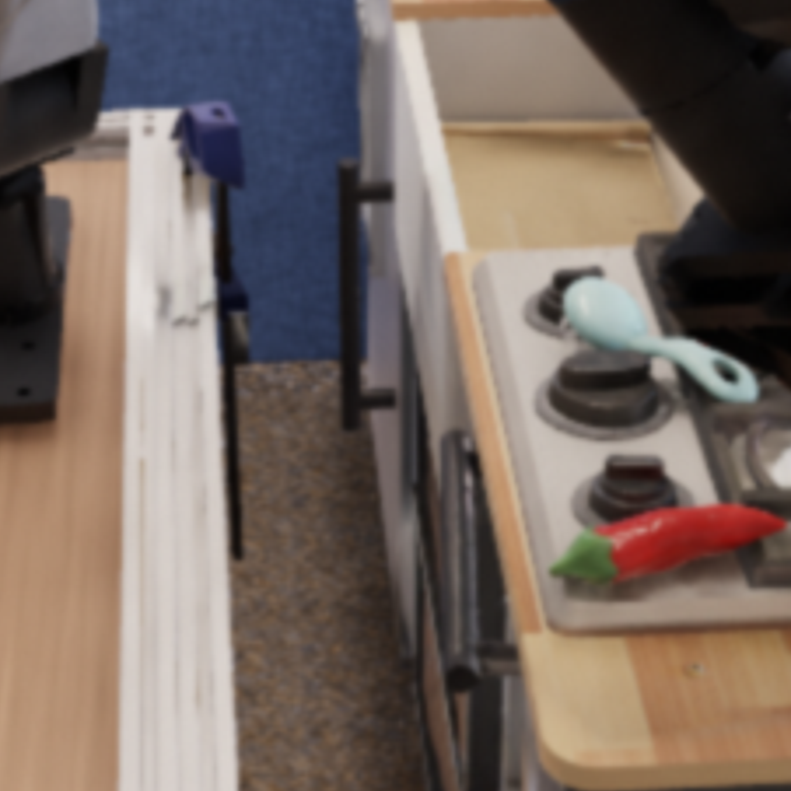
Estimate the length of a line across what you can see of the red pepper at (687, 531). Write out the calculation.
Physical span ≈ 8.6 cm
Opposite edges: (550, 568), (766, 511)
Span in the image = √((766 - 550)² + (568 - 511)²) = 223 px
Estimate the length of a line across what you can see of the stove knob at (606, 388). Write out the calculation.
Physical span ≈ 4.6 cm
Opposite edges: (549, 388), (658, 388)
Span in the image = 658 - 549 = 109 px
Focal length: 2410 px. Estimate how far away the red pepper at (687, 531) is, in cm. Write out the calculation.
Depth = focal length · physical span / span in the image = 2410 · 8.6 / 223 = 92.9 cm
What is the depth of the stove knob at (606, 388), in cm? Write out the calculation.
Depth = focal length · physical span / span in the image = 2410 · 4.6 / 109 = 101.7 cm
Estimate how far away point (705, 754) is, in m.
0.85
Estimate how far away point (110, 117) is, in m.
1.27
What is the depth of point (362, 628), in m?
1.79
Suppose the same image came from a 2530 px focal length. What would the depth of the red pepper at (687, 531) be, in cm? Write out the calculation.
Depth = focal length · physical span / span in the image = 2530 · 8.6 / 223 = 97.6 cm
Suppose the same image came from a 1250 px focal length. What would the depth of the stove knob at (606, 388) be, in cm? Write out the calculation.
Depth = focal length · physical span / span in the image = 1250 · 4.6 / 109 = 52.8 cm
